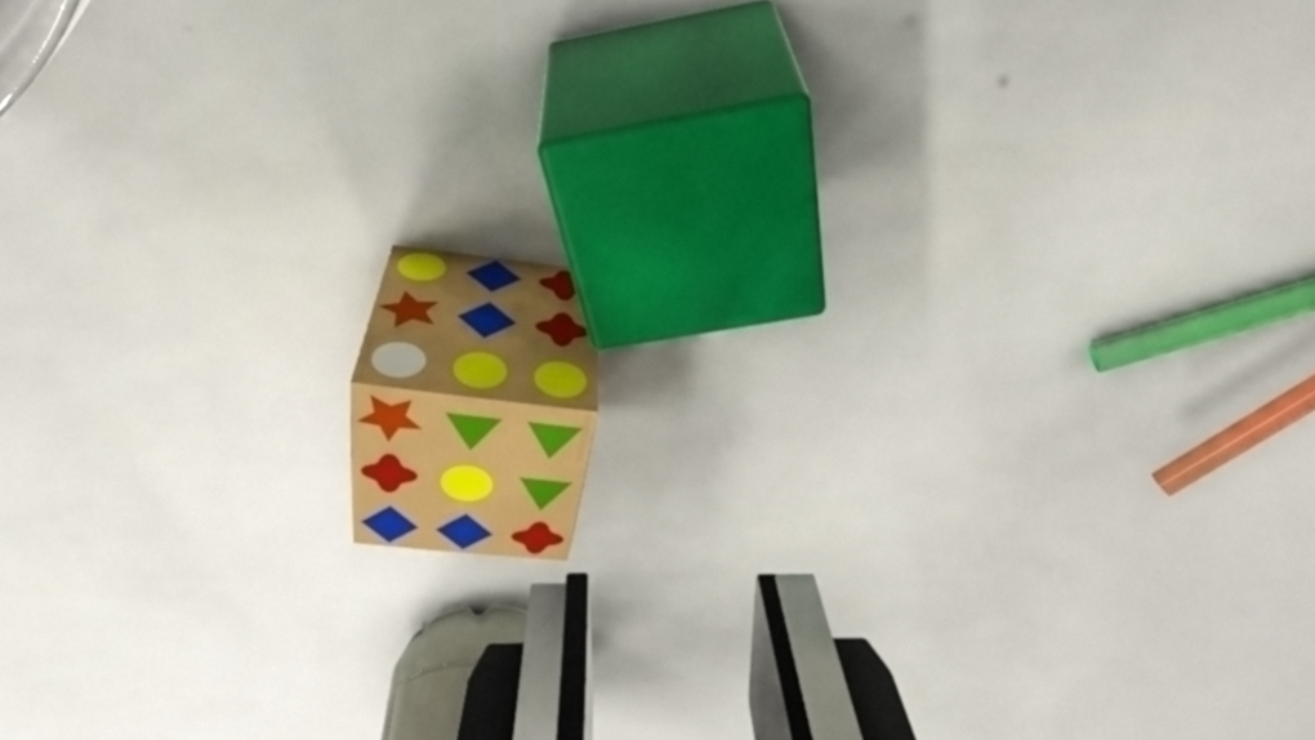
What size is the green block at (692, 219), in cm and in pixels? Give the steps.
Physical size ≈ 6.7 cm
Opposite edges: (653, 20), (715, 331)
Apparent size = sqrt((715 - 653)^2 + (331 - 20)^2) = 317 px
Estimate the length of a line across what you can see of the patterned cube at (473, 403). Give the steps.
Physical size ≈ 7.4 cm
Opposite edges: (459, 552), (487, 256)
Apparent size = sqrt((487 - 459)^2 + (552 - 256)^2) = 297 px
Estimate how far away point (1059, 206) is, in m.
0.24
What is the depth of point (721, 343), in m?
0.27
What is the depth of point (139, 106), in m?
0.22
